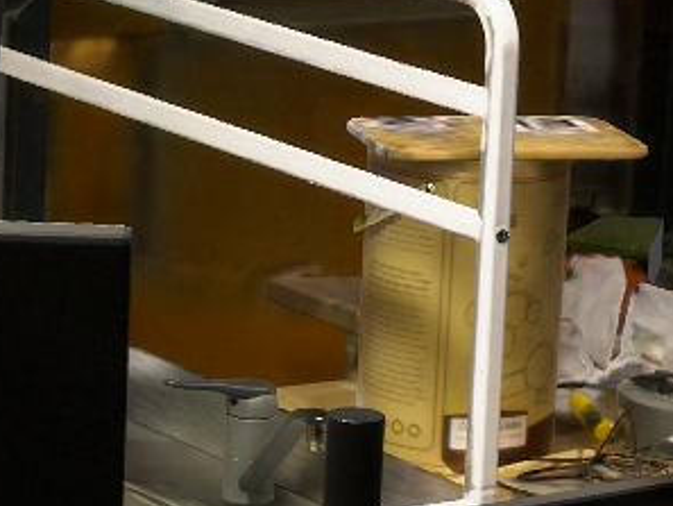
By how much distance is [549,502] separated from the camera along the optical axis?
2312mm

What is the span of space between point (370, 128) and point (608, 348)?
66.8 centimetres

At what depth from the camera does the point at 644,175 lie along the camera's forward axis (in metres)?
4.88

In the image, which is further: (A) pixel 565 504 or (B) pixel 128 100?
(B) pixel 128 100

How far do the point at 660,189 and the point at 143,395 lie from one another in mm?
1394

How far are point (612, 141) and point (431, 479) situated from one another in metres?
0.40

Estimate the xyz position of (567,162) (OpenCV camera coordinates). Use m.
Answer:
(0.202, -0.079, 3.471)

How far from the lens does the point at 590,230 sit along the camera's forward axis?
4.52m

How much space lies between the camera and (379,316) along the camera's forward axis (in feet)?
11.43

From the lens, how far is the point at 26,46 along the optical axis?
4207mm

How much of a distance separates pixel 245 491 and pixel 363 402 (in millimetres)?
191

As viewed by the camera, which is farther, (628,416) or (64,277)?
(628,416)

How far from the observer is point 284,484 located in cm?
343.1

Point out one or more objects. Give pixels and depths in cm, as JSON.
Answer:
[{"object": "wooden board", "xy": [406, 132], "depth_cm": 346.6}]

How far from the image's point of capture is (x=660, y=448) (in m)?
3.55

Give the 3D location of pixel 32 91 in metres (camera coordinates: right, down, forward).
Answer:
(-0.322, -0.170, 4.224)

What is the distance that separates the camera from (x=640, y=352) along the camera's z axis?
12.541 ft
